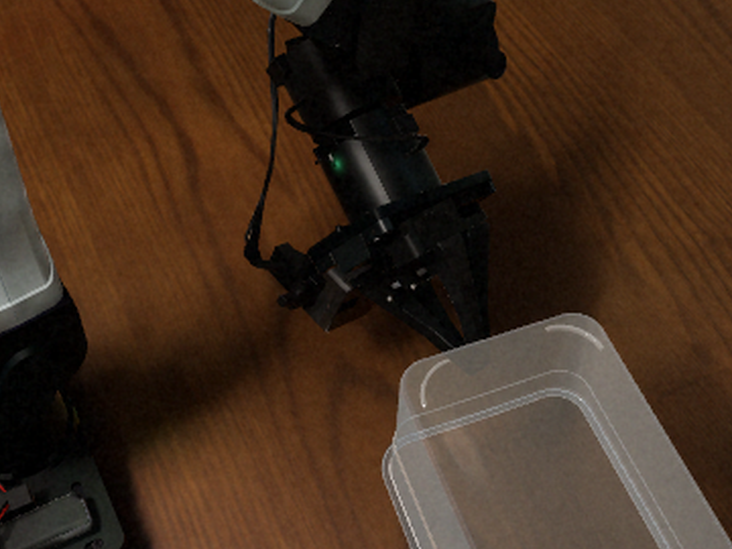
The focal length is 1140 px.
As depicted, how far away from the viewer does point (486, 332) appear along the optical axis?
0.64 meters

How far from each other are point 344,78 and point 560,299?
25.8 cm

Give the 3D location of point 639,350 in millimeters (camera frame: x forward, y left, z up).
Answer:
(770, -184, -51)

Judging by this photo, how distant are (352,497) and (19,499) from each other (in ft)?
0.64

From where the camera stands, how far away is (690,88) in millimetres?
922

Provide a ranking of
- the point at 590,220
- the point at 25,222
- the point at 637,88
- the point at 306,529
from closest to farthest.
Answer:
the point at 25,222, the point at 306,529, the point at 590,220, the point at 637,88

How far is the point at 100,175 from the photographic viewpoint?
2.853 feet

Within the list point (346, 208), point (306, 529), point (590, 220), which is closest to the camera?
point (346, 208)

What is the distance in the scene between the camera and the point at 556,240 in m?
0.83

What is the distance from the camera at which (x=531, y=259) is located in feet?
2.68

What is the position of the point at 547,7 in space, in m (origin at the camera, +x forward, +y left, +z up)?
(0.985, -0.158, 0.232)

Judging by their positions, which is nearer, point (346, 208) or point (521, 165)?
point (346, 208)

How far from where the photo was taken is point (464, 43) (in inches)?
25.99

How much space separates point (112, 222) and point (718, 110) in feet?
1.58

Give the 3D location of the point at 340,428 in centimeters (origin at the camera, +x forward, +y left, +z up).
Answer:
(73.6, 1.6, -9.8)

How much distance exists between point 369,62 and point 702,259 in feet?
1.12

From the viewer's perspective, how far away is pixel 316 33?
56.3cm

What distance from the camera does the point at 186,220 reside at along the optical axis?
2.762ft

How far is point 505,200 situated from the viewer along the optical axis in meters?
0.85

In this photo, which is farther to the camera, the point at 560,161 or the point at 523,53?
the point at 523,53

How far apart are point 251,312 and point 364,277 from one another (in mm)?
180

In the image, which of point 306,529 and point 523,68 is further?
point 523,68

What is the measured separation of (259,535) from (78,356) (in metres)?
0.16
